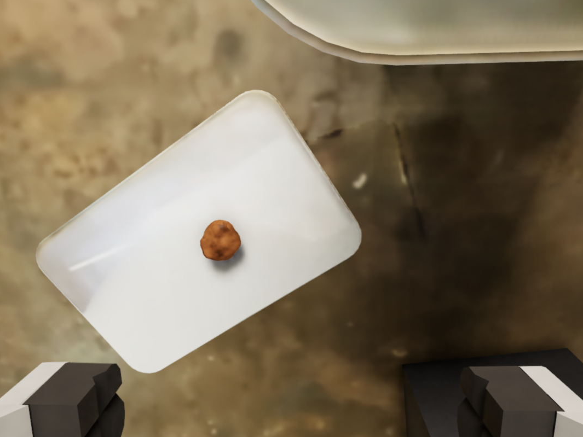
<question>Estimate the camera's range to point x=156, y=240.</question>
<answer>279 mm</answer>
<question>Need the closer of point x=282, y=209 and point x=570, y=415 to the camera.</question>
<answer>Point x=570, y=415</answer>
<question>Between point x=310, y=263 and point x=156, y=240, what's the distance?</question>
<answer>103 mm</answer>
